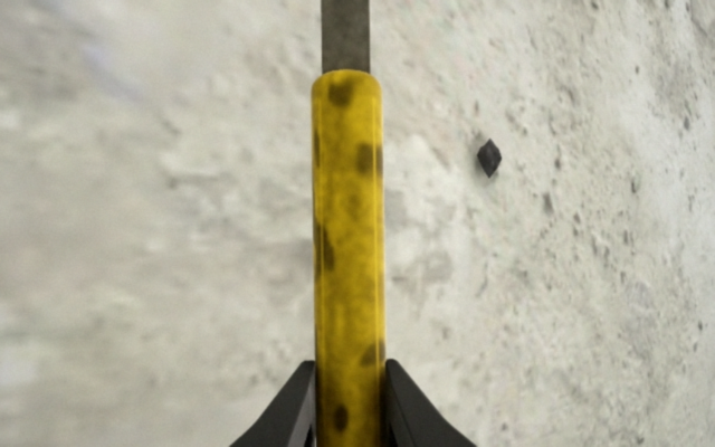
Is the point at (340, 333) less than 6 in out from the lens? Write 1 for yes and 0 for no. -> 1
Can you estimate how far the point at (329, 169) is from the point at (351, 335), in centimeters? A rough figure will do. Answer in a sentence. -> A straight line from the point at (351, 335) to the point at (329, 169) would be 4 cm long.
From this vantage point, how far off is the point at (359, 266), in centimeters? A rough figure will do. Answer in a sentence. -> The estimated depth of the point at (359, 266) from the camera is 10 cm.
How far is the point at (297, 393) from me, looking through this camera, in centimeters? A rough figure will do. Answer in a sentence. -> The point at (297, 393) lies at roughly 9 cm from the camera.
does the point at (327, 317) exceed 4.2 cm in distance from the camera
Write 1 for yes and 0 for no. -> 1
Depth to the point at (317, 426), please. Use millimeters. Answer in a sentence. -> In this image, the depth of the point at (317, 426) is roughly 104 mm.
